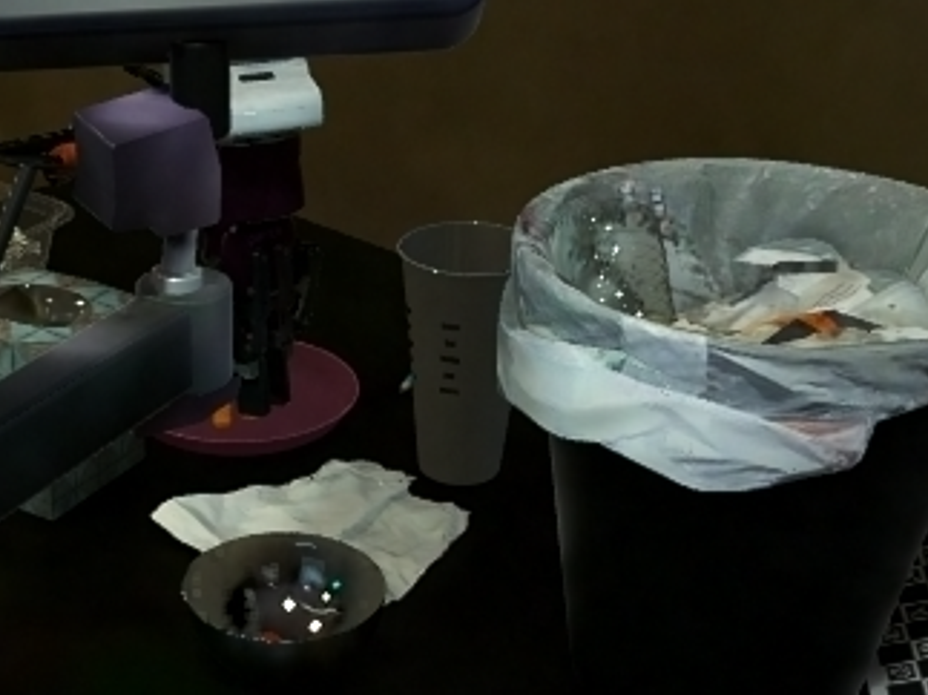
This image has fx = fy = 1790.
distance from camera to the small bowl: 112.3 centimeters
the small bowl_width: 11.7 centimeters
